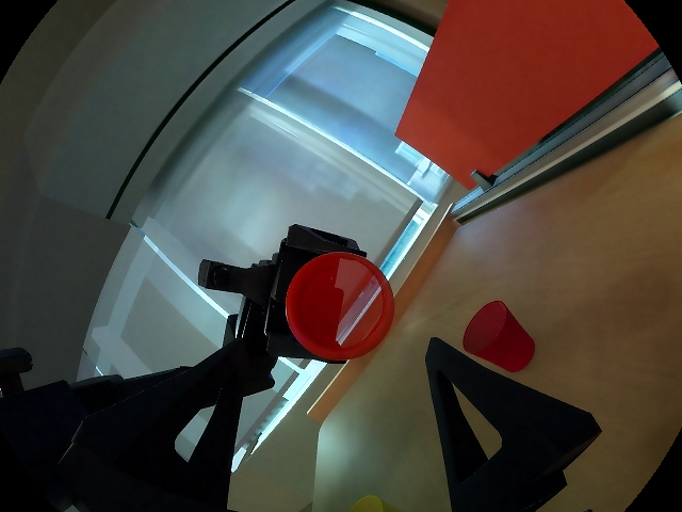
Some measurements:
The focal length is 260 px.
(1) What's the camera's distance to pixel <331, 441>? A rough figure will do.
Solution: 64 cm or so.
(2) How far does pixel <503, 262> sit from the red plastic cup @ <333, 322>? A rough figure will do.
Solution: About 49 cm, straight-line.
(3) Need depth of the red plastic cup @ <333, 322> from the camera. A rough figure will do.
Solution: 13 cm, roughly.
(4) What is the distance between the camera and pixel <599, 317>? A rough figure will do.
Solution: 19 cm, roughly.
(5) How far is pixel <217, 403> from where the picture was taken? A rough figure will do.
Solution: Around 8 cm.
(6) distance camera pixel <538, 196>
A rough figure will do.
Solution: The depth is 47 cm.
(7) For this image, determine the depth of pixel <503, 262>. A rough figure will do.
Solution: 48 cm from the camera.
